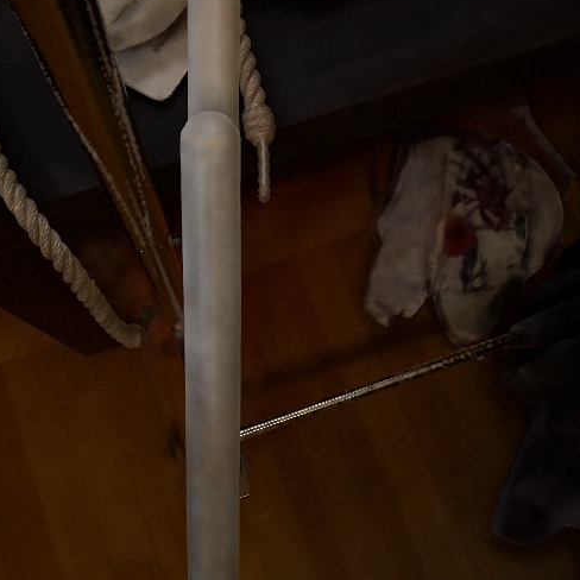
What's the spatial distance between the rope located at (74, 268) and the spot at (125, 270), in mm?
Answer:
Estimated: 465 mm.
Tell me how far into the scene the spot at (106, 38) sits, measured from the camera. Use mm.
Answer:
205 mm, roughly.
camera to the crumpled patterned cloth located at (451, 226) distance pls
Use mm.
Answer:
The depth is 787 mm.
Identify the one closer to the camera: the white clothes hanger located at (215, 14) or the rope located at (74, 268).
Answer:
The white clothes hanger is closer to the camera.
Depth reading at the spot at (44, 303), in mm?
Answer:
I'd say 506 mm.
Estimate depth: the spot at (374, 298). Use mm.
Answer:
I'd say 773 mm.
